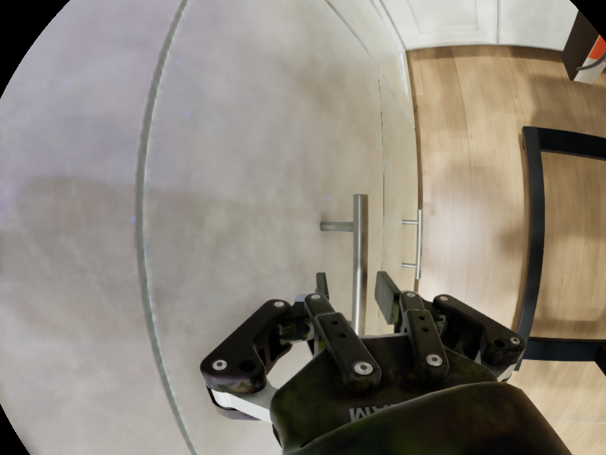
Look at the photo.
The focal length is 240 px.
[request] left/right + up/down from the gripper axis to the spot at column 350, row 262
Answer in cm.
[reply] To line the gripper up with the spot at column 350, row 262 in its own frame, it should move 1.2 centimetres to the right and 1.0 centimetres down.
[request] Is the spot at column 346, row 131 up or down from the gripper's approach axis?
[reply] In the gripper frame, the vertical direction toward the spot at column 346, row 131 is up.
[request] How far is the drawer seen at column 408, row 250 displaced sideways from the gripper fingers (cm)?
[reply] With respect to the gripper tips, the lateral displacement of the drawer seen at column 408, row 250 is 17.9 centimetres to the right.
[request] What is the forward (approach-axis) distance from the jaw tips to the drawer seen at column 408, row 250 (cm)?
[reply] The axial distance from the jaws to the drawer seen at column 408, row 250 is 30.9 centimetres.
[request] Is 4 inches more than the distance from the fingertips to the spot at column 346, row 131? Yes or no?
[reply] no
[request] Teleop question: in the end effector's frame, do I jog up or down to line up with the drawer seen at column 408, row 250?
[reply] For pointing at the drawer seen at column 408, row 250, the required vertical shift in the end effector's frame is down.
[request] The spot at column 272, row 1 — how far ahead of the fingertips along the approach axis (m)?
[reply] The approach depth from the fingertips to the spot at column 272, row 1 is about 0.008 metres.
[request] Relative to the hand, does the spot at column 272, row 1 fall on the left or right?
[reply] The lateral correction needed for the spot at column 272, row 1 is to the left.
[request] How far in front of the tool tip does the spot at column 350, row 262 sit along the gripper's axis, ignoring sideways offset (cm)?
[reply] Ignoring sideways offset, the spot at column 350, row 262 is ahead of the fingertips along the gripper's pointing direction by 7.2 centimetres.
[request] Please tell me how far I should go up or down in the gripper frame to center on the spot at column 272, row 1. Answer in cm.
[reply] For the arm to point straight at the spot at column 272, row 1, its up/down shift in gripper coordinates is 21.8 centimetres up.
